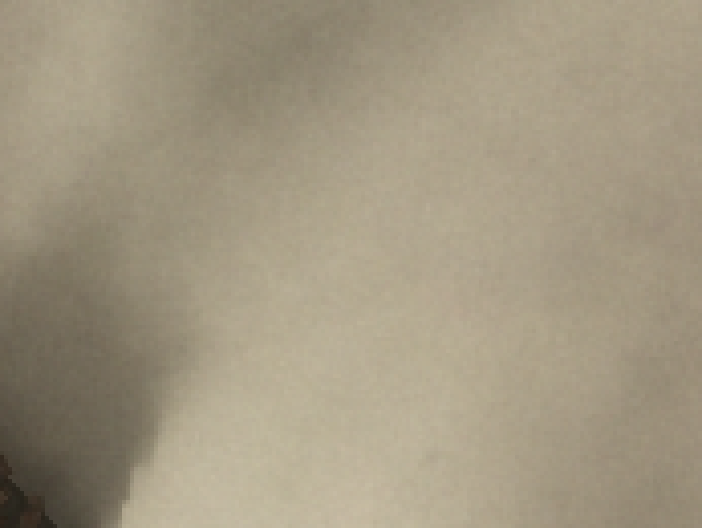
Need depth of the point at <395, 140> from the camera.
Roughly 829 mm.

Guess how far the point at <180, 436> is from the lens.
Roughly 814 mm.

Measure the point at <679, 136> to the point at <334, 115>, straight line.
Roughly 67 mm.

What's the distance from my viewpoint to the point at <342, 396>?
Roughly 799 mm.

